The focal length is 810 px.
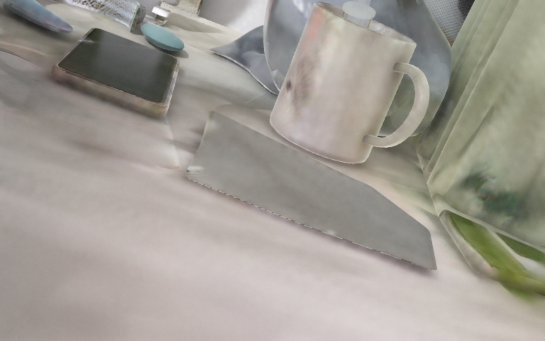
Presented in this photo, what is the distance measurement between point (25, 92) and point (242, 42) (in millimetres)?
355

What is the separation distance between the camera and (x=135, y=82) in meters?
0.580

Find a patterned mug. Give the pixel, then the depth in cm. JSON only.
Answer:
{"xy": [316, 116], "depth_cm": 61.3}

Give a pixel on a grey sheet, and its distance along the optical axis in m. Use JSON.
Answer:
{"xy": [352, 214], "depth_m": 0.513}

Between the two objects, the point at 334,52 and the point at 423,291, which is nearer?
the point at 423,291

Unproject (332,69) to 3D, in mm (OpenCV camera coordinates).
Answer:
(44, -74, 603)

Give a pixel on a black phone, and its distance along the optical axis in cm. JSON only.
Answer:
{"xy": [120, 72], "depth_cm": 59.0}

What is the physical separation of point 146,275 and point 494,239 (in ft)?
0.915

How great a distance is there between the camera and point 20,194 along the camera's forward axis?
0.386 metres

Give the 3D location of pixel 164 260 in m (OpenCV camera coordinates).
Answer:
(-0.052, 0.043, 0.392)

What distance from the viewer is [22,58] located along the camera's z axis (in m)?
0.564

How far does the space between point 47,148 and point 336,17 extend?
0.254 meters

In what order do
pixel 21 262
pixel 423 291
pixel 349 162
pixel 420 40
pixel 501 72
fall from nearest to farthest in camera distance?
1. pixel 21 262
2. pixel 423 291
3. pixel 501 72
4. pixel 349 162
5. pixel 420 40

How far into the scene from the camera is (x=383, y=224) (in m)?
0.519

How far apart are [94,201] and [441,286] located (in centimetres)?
20.4

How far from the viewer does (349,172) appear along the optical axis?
24.21 inches

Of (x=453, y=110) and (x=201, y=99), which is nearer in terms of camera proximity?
(x=201, y=99)

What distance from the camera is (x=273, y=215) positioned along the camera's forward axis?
471mm

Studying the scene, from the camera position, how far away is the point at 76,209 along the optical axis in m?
0.391

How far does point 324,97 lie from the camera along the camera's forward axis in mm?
609
